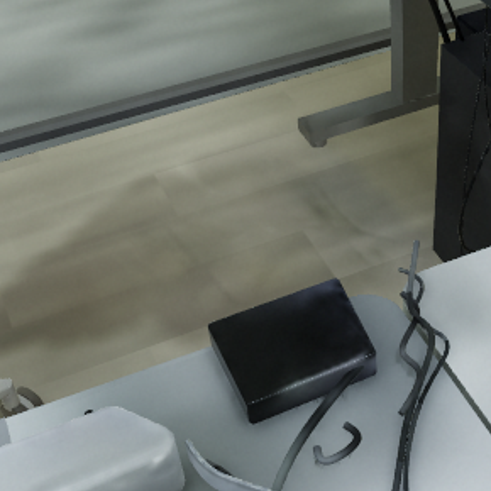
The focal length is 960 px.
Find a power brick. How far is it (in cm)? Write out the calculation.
Position in the image: (303, 342)
Opposite edges: (226, 375), (360, 321)
Apparent span = √((360 − 226)² + (375 − 321)²) = 144 px
True span ≈ 11.9 cm
Depth = focal length × true span ÷ apparent span = 960 × 11.9 ÷ 144 = 79.3 cm
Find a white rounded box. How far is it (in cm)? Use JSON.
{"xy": [100, 473], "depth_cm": 65.4}
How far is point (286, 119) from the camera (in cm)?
228.8
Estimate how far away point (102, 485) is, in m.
0.657
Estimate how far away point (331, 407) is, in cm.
76.6
